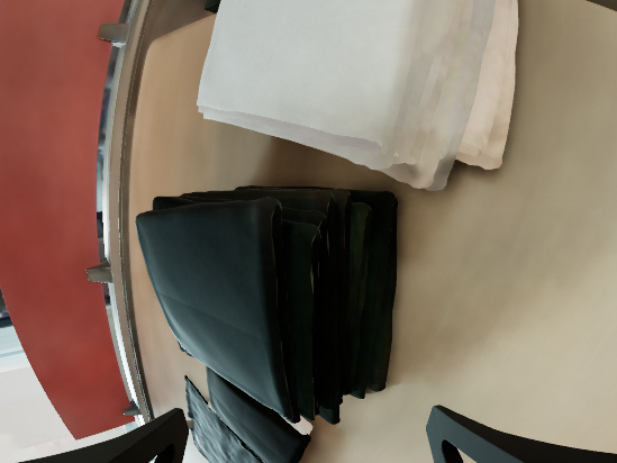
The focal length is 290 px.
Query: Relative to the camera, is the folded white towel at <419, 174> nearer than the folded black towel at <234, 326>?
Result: Yes
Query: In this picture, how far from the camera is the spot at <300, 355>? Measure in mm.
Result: That's 156 mm.
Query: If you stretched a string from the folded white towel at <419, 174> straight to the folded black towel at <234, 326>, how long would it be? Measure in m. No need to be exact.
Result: It comes to 0.14 m.
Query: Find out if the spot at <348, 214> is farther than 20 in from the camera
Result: No
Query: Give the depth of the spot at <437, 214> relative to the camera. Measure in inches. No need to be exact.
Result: Approximately 7 in.
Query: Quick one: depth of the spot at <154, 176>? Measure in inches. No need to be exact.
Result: Estimated at 18 in.
